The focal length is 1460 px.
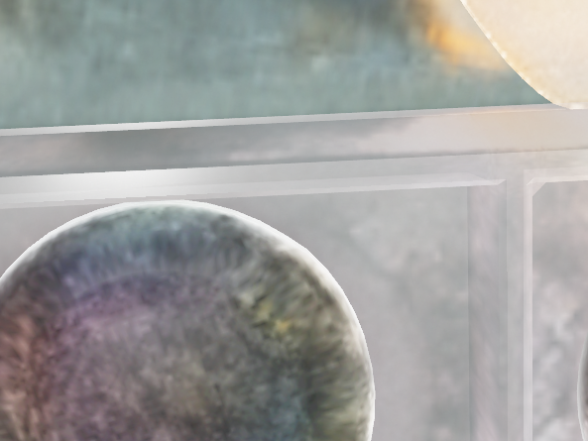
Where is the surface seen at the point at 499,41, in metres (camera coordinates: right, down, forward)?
(0.022, -0.019, 0.159)

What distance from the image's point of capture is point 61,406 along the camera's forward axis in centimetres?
15.6

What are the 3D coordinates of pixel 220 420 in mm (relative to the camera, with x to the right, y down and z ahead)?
(-8, 21, 156)

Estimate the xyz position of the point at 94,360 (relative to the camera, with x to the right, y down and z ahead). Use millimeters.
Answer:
(-21, 15, 154)

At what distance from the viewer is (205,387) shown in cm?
15.5

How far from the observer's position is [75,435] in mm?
156

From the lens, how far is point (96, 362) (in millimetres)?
154

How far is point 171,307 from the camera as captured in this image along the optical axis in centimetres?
15.3

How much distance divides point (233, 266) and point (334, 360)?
15mm

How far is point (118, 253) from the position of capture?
153 millimetres

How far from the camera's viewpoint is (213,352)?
155 millimetres

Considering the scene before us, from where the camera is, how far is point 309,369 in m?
0.157

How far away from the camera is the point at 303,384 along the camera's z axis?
0.515 ft
